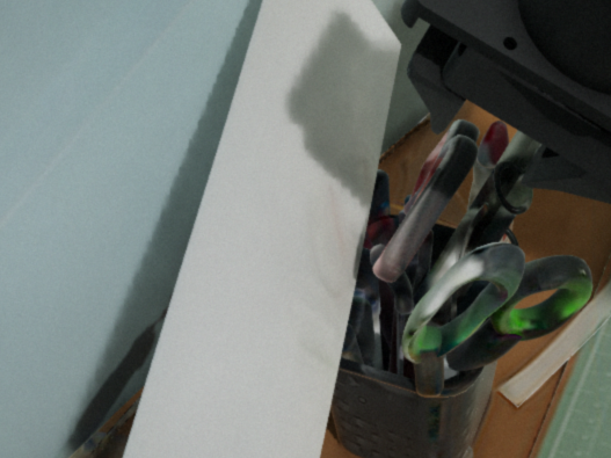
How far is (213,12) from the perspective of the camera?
0.53m

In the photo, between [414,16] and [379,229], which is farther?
[379,229]

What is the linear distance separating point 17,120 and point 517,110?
0.22 meters

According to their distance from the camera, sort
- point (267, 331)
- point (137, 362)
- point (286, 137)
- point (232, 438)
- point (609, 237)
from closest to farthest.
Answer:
point (232, 438) → point (267, 331) → point (286, 137) → point (137, 362) → point (609, 237)

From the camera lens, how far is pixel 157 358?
0.37 metres

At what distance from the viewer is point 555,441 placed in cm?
56.6

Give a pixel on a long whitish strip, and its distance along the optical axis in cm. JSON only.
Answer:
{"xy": [522, 380], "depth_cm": 59.1}

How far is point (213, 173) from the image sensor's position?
41.8 cm

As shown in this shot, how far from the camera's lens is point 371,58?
1.812 ft

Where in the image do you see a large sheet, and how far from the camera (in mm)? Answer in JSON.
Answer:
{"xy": [259, 293], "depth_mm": 431}

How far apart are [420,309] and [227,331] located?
0.233ft

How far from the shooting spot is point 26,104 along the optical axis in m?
0.46

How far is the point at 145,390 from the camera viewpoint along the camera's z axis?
1.185 ft

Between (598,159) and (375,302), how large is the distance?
0.21 meters

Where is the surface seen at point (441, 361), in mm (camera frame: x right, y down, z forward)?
(55, 53, 462)

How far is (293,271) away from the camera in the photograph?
45.6 centimetres

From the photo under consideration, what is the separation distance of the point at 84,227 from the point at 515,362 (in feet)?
0.78

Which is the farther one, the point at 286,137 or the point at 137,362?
the point at 137,362

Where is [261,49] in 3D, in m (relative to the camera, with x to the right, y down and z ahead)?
(-0.018, -0.073, 0.465)
